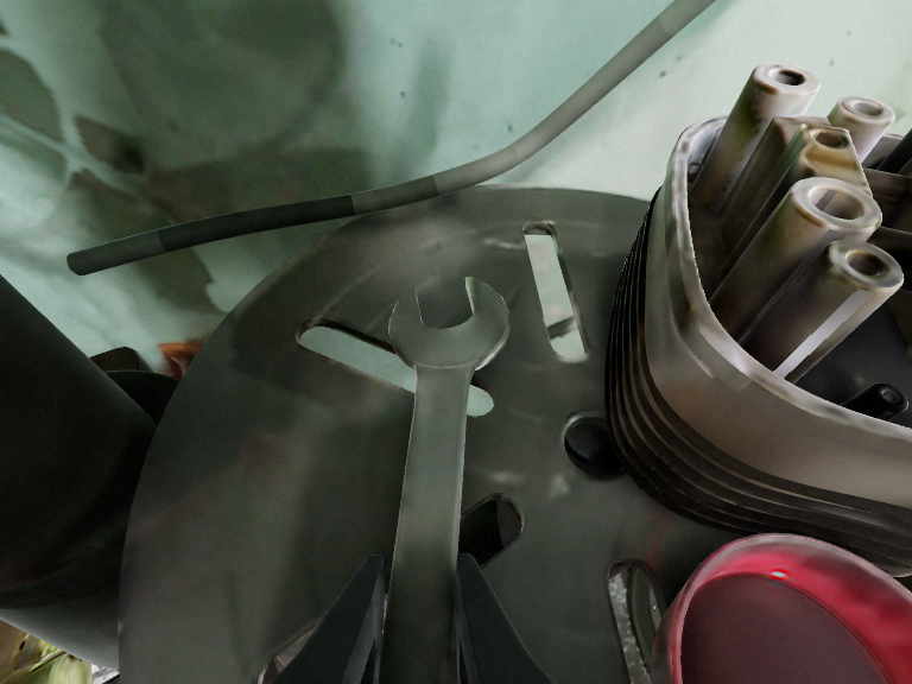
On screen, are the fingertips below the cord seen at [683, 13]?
yes
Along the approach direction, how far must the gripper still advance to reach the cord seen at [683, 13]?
approx. 105 mm
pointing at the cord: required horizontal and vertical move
right 86 mm and up 128 mm
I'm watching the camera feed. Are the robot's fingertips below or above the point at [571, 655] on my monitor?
above
